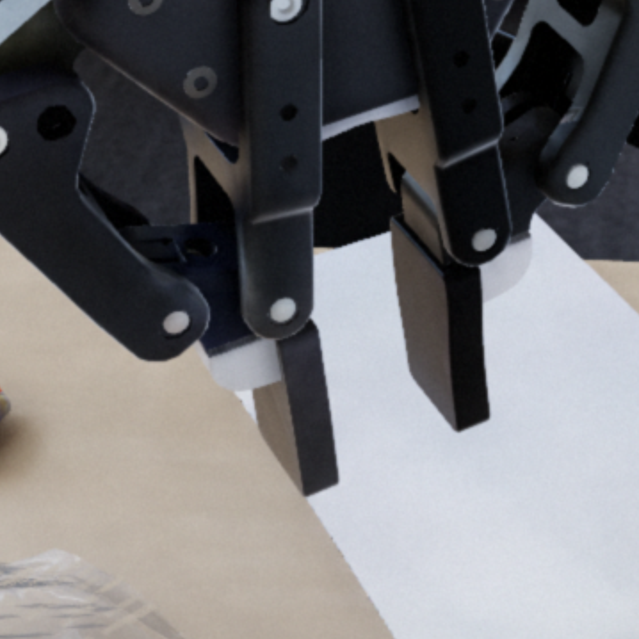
> Guess how far the point at [159, 47] is from the lens.
A. 51.7cm
B. 26.5cm
B. 26.5cm
> Guess how far the point at [59, 237] is from the lens.
A. 14.3cm
B. 27.5cm
B. 27.5cm
> Guess how far the point at [356, 230] is from the lens.
A. 79.1cm
B. 209.3cm
C. 128.7cm
D. 340.4cm
A. 79.1cm
> Guess how far the point at [349, 116] is from the lens.
A. 28.8cm
B. 58.6cm
A. 28.8cm
> Guess how far the point at [299, 296] is from the lens.
A. 48.0cm
B. 30.1cm
B. 30.1cm
> Guess how far the point at [561, 449] is from the lens.
A. 82.3cm
B. 172.5cm
C. 361.6cm
D. 39.2cm
D. 39.2cm
